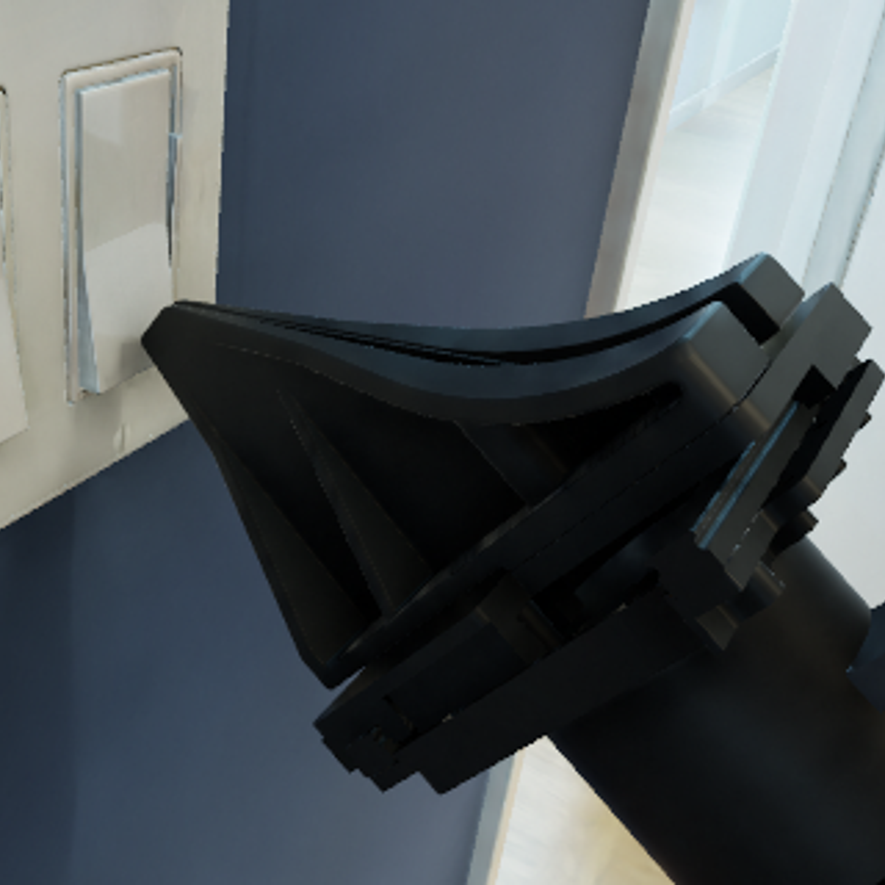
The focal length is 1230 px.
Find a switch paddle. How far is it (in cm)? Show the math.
Position in the image: (106, 286)
Edge pixels: (121, 78), (126, 381)
Size in the image = sqrt((126 - 121)^2 + (381 - 78)^2) = 303 px
Actual size: about 6.1 cm
Depth = focal length * actual size / size in the image = 1230 * 6.1 / 303 = 24.8 cm
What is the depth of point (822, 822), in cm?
18.7
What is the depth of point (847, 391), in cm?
19.4
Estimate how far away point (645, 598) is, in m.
0.17
